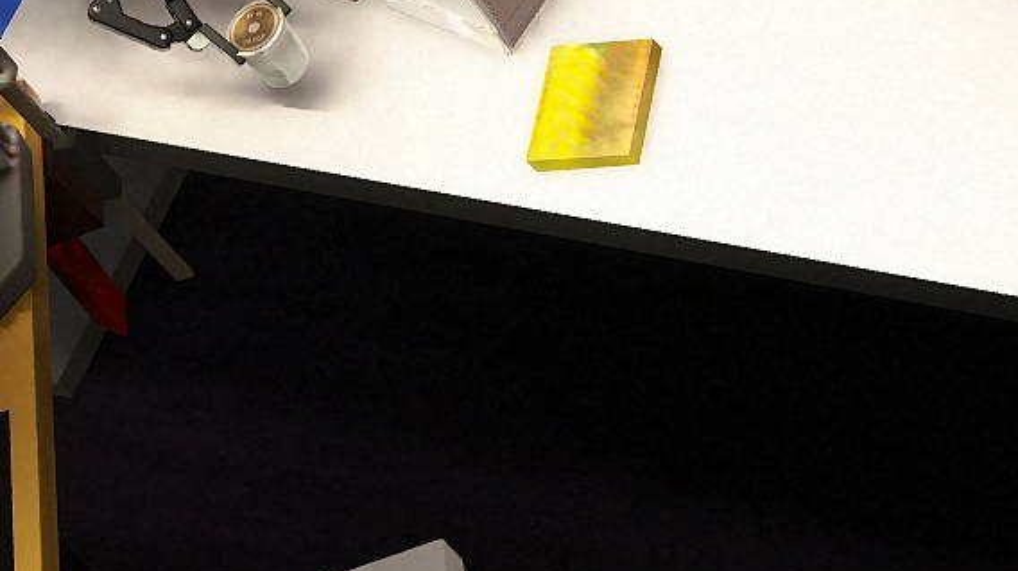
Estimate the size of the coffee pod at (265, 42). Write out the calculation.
True span ≈ 6.2 cm
Edges: (242, 7), (293, 84)
Span in pixels = √((293 − 242)² + (84 − 7)²) = 92 px
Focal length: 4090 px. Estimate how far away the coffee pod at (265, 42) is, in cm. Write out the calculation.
Depth = focal length × true span / span in pixels = 4090 × 6.2 / 92 = 275.6 cm
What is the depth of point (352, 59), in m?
2.789
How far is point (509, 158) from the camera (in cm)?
268.1
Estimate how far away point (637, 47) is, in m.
2.669
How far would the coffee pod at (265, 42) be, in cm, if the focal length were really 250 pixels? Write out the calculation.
Depth = focal length × true span / span in pixels = 250 × 6.2 / 92 = 16.8 cm
